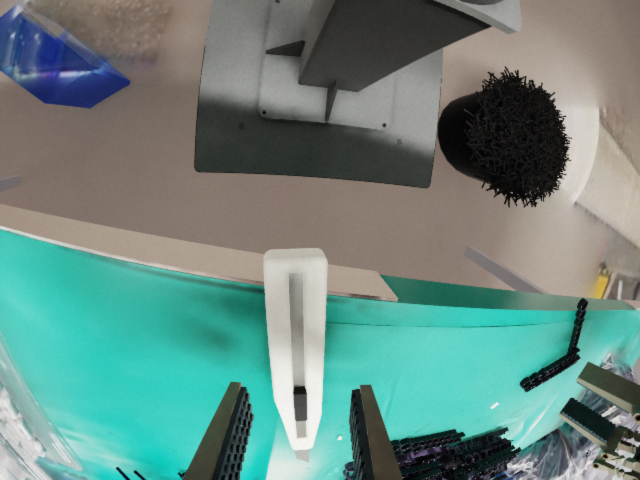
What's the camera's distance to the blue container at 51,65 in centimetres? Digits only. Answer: 39.6
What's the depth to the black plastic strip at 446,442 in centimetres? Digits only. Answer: 17.1
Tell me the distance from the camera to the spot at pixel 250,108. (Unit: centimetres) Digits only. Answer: 48.9
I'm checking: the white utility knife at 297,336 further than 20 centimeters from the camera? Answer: no
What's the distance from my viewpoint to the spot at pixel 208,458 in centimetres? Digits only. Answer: 6.1
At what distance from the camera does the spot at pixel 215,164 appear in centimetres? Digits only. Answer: 51.2
